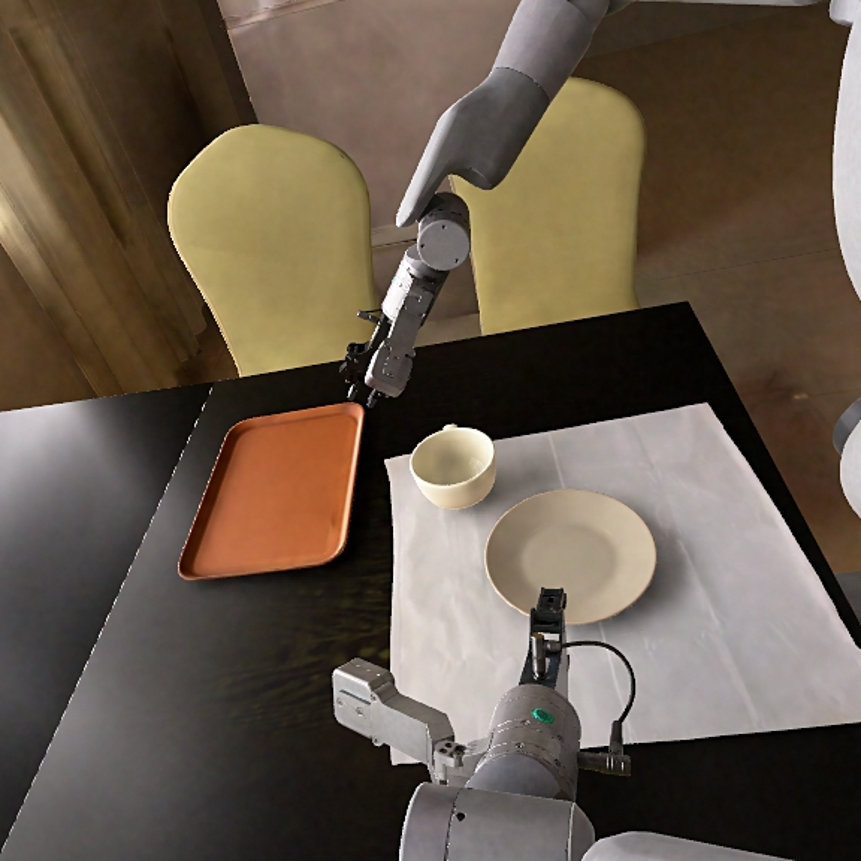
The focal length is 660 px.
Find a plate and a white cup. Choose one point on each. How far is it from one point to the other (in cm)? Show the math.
Plate: at (564, 525), depth ≈ 73.7 cm
White cup: at (446, 473), depth ≈ 83.2 cm
Difference in the image plane ≈ 13.8 cm
Depth difference = 83.2 - 73.7 = 9.5 cm
Distance = sqrt(difference in the image plane^2 + depth difference^2) = sqrt(13.8^2 + 9.5^2) = 16.8 cm
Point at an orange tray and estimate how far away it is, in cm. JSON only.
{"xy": [299, 476], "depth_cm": 91.7}
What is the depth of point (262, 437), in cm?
100.5
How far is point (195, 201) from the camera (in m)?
1.456
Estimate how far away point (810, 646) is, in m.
0.582
